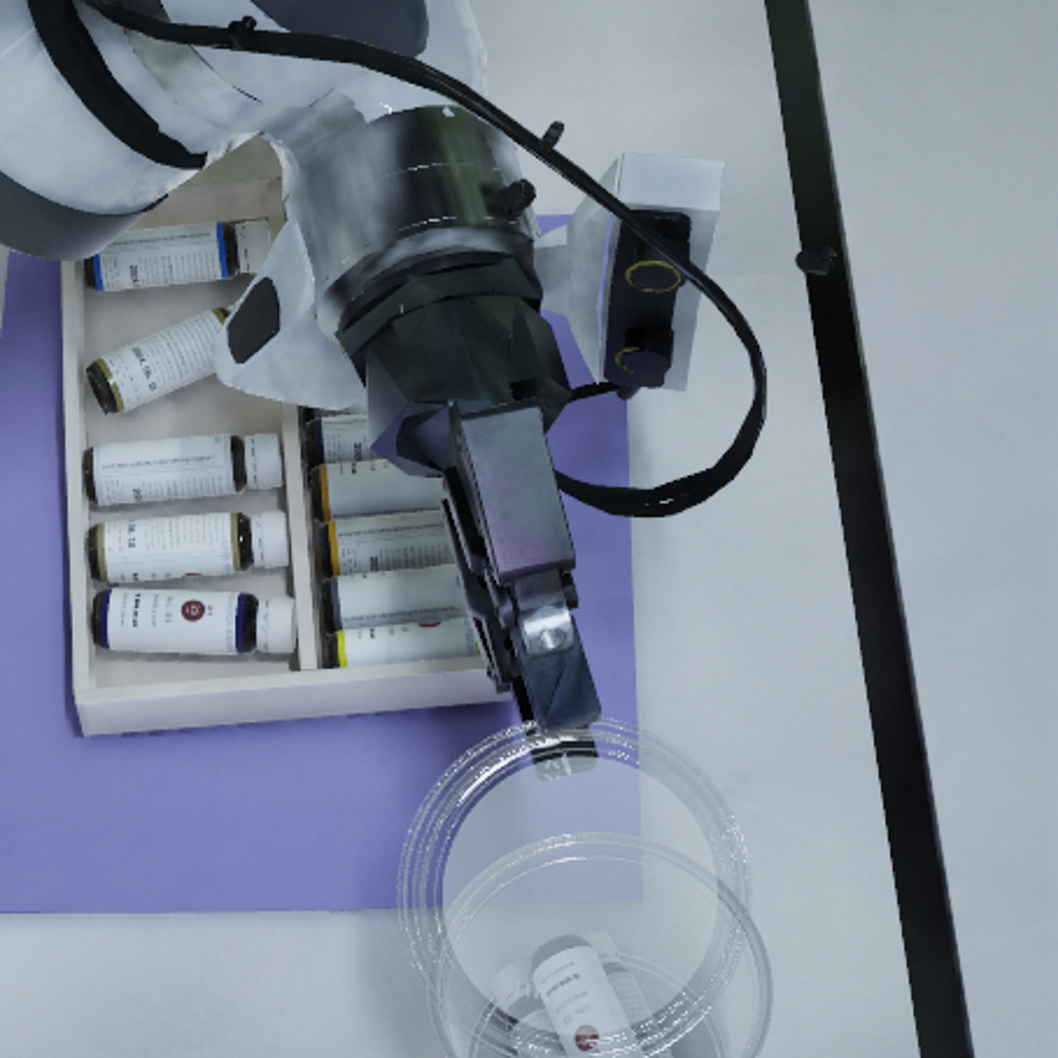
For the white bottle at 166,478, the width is 2.3 cm.
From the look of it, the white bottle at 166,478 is 128.9 cm from the camera.
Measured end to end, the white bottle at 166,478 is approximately 6.4 cm.
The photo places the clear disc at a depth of 109.8 cm.
